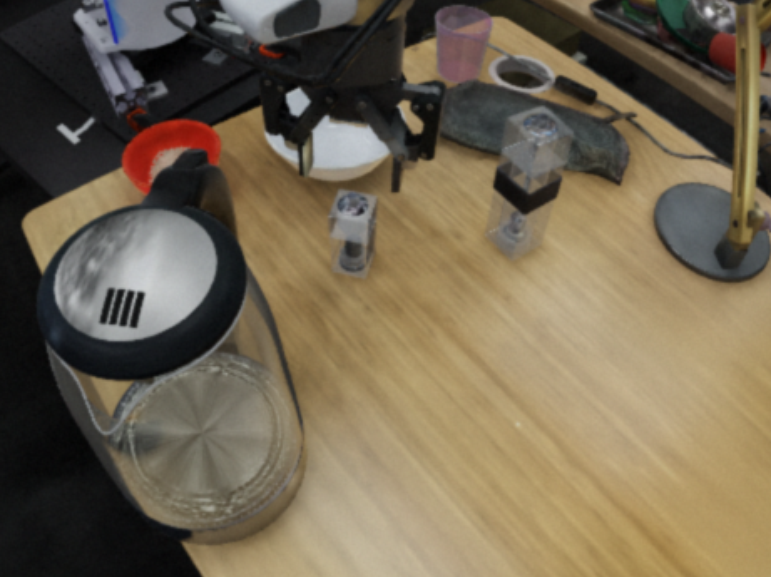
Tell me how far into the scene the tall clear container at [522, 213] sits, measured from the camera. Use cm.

61.5 cm.

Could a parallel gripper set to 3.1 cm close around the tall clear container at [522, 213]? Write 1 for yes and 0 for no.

0

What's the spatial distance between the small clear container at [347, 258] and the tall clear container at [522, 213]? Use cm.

17.0 cm.

